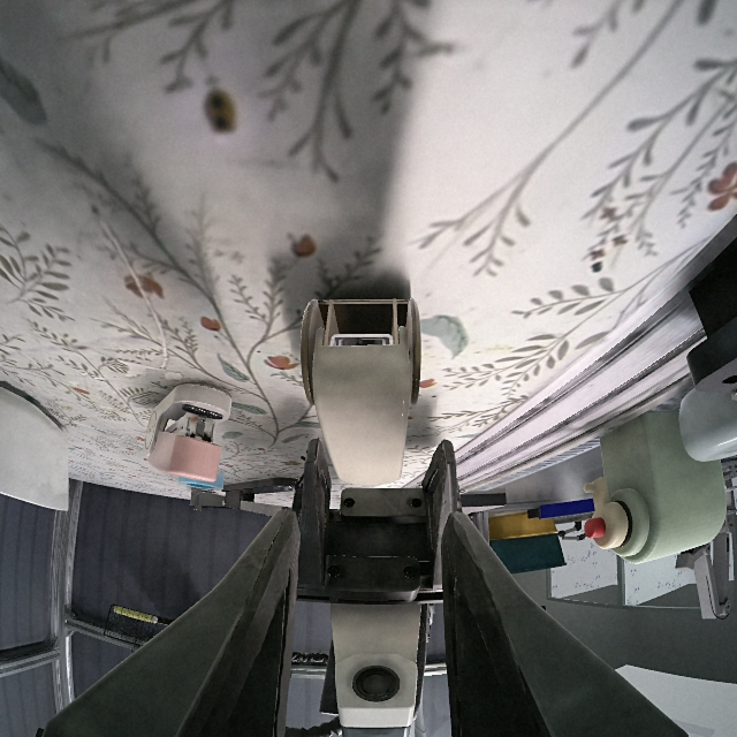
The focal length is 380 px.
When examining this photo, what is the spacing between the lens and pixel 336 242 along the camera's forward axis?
0.081 metres

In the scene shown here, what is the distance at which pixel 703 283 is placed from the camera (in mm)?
86

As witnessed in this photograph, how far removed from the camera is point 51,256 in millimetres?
77

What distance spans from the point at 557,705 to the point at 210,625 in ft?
0.175

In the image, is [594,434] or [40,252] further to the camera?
[594,434]

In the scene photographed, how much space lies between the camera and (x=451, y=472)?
151 millimetres

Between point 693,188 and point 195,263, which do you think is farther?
point 195,263

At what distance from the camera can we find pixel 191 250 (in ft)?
0.269

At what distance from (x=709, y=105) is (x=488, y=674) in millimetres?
127

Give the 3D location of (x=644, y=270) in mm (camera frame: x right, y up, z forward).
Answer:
(74, 26, 82)

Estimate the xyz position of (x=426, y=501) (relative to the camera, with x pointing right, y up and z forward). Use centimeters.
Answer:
(3.2, -7.4, 20.2)

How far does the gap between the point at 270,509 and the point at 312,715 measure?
0.668 metres

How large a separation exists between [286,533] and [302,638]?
0.834 metres

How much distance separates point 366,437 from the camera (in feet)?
0.305

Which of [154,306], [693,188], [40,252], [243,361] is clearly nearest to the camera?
[693,188]

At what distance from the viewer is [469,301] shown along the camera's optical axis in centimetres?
10.0

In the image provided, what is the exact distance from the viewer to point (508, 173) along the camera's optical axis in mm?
62
